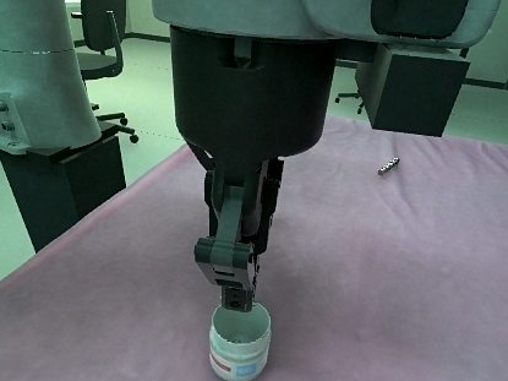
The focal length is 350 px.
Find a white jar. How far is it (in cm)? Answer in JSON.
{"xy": [247, 331], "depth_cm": 31.0}
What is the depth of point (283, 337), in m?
0.318
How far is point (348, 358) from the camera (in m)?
0.306
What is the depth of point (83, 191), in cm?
62.3
